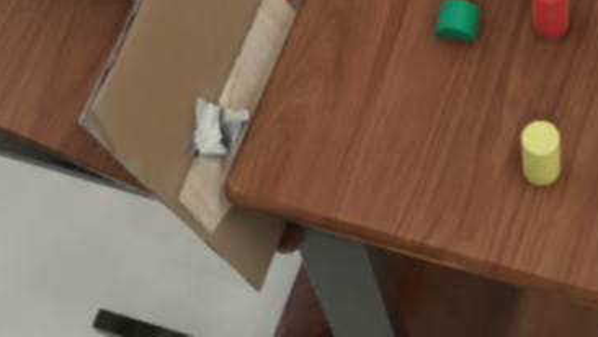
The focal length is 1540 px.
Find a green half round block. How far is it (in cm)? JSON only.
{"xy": [455, 26], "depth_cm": 132.7}
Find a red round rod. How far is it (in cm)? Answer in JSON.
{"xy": [548, 15], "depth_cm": 130.1}
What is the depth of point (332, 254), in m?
1.442
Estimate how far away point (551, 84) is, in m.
1.311
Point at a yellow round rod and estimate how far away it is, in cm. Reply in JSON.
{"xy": [541, 156], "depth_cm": 121.4}
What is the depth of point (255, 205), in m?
1.288
